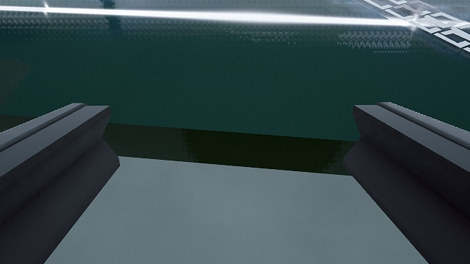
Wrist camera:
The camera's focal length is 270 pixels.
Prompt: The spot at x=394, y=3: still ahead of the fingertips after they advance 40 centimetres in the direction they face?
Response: No.

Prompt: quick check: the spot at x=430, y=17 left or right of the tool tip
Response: right

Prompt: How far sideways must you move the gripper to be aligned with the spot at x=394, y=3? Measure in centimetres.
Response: 17.2 to the right

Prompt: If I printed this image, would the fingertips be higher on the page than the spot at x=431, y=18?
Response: No.

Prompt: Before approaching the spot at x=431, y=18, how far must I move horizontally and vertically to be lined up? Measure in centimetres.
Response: 19.4 to the right; 4.4 up

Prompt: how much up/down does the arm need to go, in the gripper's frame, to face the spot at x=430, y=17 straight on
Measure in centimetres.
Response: 4.4 up

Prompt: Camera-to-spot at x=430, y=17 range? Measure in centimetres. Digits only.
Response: 26.0

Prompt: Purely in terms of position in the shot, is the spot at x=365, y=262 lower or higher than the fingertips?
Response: Lower.

